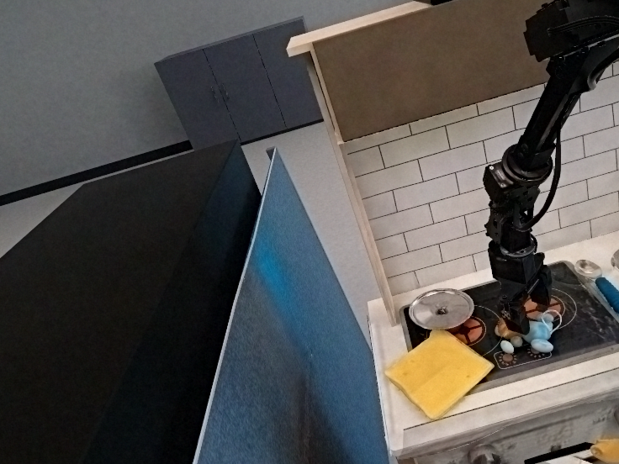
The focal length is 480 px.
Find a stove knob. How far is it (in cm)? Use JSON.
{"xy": [480, 463], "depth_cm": 56.8}
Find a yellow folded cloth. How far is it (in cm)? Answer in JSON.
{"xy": [447, 380], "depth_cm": 60.6}
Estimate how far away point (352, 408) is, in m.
1.103
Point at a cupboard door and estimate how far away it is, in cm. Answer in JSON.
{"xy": [475, 60], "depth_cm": 53.9}
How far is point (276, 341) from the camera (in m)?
0.766
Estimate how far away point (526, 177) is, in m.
0.462
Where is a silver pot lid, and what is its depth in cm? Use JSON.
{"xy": [434, 309], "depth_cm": 72.3}
